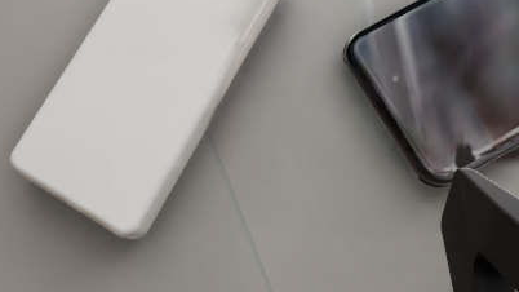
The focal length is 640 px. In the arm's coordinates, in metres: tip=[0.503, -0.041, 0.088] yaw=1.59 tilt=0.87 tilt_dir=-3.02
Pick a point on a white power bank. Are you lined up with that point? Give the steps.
White power bank: pixel (190, 31)
Spot straight below the gripper: (250, 236)
Offset right in the image ≈ -0.027 m
Offset up in the image ≈ 0.089 m
Image right, in the arm's axes = (cos(yaw), sin(yaw)) = (cos(1.59), sin(1.59)) = (-0.019, 1.000)
Image up, in the arm's axes = (-sin(yaw), cos(yaw)) = (-1.000, -0.019)
Move = offset right × image right + offset up × image up = -0.027 × (-0.019, 1.000) + 0.089 × (-1.000, -0.019) = (-0.088, -0.029) m
Target = tip + move = (0.503, -0.041) + (-0.088, -0.029) = (0.415, -0.070) m
Distance to move = √((-0.088)² + (-0.029)²) = 0.093 m
Lined up (within 0.02 m)? 0.093 ≥ 0.02, so no
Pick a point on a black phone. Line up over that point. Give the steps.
Black phone: pixel (460, 97)
Spot straight below the gripper: (250, 236)
Offset right in the image ≈ 0.092 m
Offset up in the image ≈ 0.061 m
Image right, in the arm's axes = (cos(yaw), sin(yaw)) = (cos(1.59), sin(1.59)) = (-0.019, 1.000)
Image up, in the arm's axes = (-sin(yaw), cos(yaw)) = (-1.000, -0.019)
Move = offset right × image right + offset up × image up = 0.092 × (-0.019, 1.000) + 0.061 × (-1.000, -0.019) = (-0.063, 0.091) m
Target = tip + move = (0.503, -0.041) + (-0.063, 0.091) = (0.440, 0.050) m
Distance to move = √((-0.063)² + 0.091²) = 0.111 m
Lined up before moving (within 0.02 m)? 0.111 ≥ 0.02, so no
